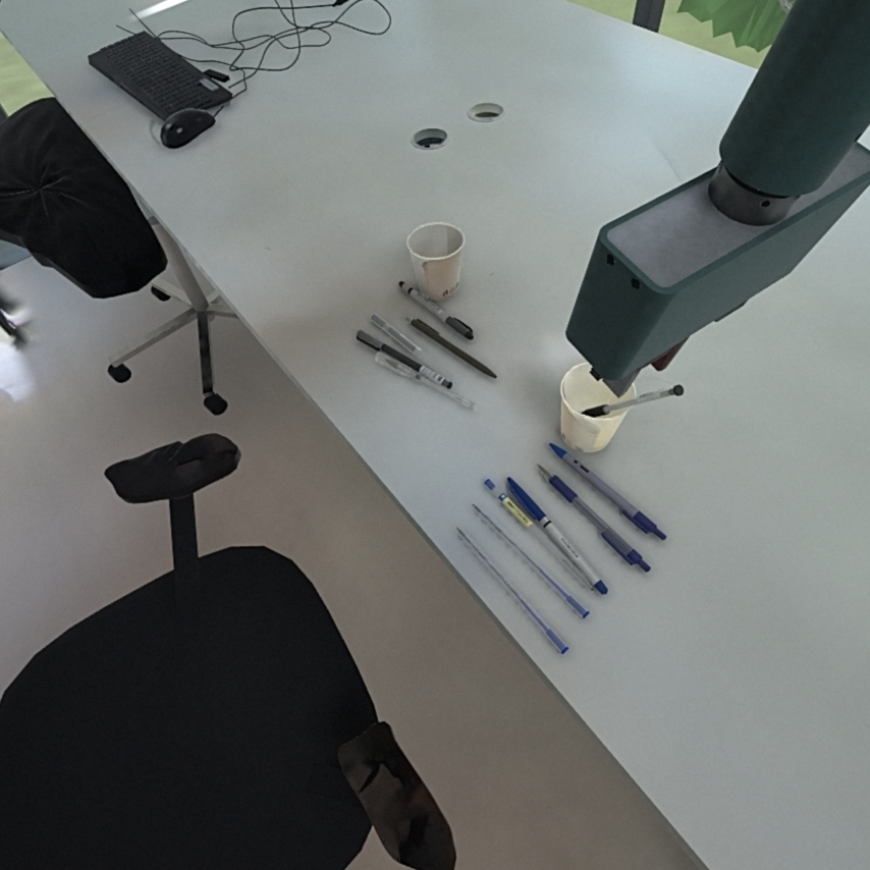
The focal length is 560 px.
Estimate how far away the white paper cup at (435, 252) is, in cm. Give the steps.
Physical size ≈ 9.3 cm
Opposite edges: (435, 222), (435, 299)
Size in the image = 299 - 222 = 77 px
Depth = focal length · physical size / size in the image = 560 · 9.3 / 77 = 67.6 cm
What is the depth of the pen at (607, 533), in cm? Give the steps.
Physical size ≈ 13.9 cm
Opposite edges: (536, 465), (647, 571)
Size in the image = √((647 - 536)² + (571 - 465)²) = 153 px
Depth = focal length · physical size / size in the image = 560 · 13.9 / 153 = 50.9 cm
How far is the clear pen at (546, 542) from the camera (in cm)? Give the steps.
Physical size ≈ 14.1 cm
Opposite edges: (486, 479), (593, 591)
Size in the image = √((593 - 486)² + (591 - 479)²) = 155 px
Depth = focal length · physical size / size in the image = 560 · 14.1 / 155 = 50.9 cm
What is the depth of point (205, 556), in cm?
85.1
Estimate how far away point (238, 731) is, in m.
0.686
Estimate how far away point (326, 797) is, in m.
0.630
